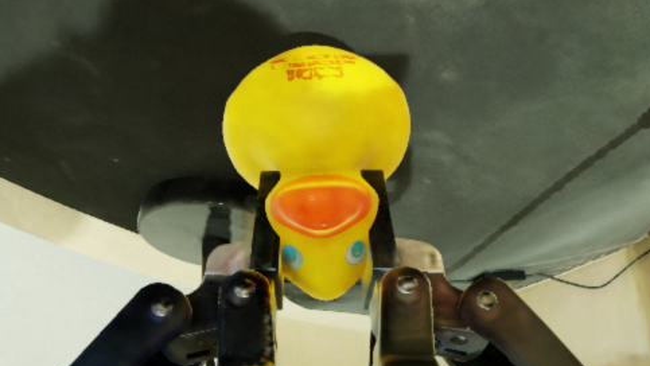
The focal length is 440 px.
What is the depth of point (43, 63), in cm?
19.6
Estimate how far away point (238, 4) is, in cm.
17.5
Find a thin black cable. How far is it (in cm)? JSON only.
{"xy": [517, 275], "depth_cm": 38.5}
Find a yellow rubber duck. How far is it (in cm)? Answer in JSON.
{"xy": [326, 101], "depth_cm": 11.8}
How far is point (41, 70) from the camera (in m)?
0.20
